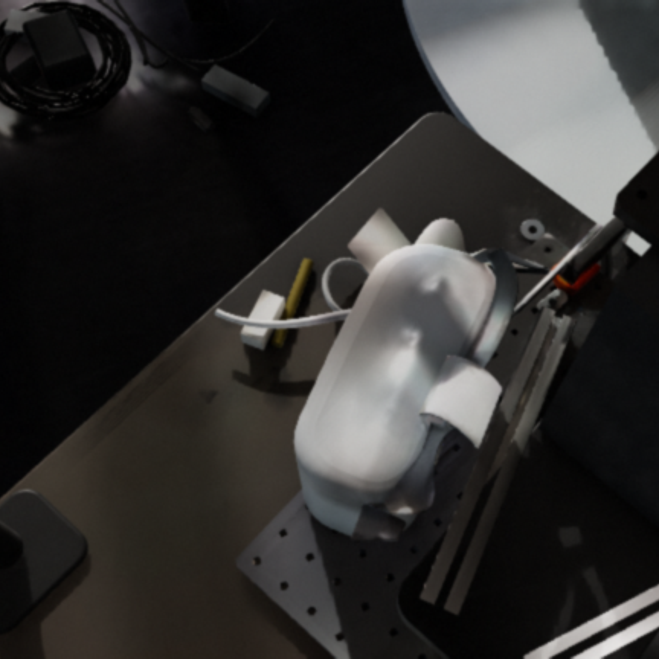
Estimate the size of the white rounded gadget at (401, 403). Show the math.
Physical span: about 20.2 cm
Opposite edges: (342, 532), (471, 253)
Apparent span = sqrt((471 - 342)^2 + (532 - 253)^2) = 307 px
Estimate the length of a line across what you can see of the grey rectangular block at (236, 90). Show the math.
Physical span: about 13.6 cm
Opposite edges: (206, 75), (266, 106)
Apparent span = sqrt((266 - 206)^2 + (106 - 75)^2) = 68 px
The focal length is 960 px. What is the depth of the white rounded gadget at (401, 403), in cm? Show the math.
Depth = focal length * physical span / apparent span = 960 * 20.2 / 307 = 63.2 cm
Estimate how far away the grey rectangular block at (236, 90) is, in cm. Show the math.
Depth = focal length * physical span / apparent span = 960 * 13.6 / 68 = 192.0 cm
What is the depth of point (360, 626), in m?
0.643
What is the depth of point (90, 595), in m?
0.648
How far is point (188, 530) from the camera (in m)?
0.672
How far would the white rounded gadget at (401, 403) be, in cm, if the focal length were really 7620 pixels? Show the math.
Depth = focal length * physical span / apparent span = 7620 * 20.2 / 307 = 501.4 cm
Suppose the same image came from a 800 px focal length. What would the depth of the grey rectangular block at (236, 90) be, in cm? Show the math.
Depth = focal length * physical span / apparent span = 800 * 13.6 / 68 = 160.0 cm
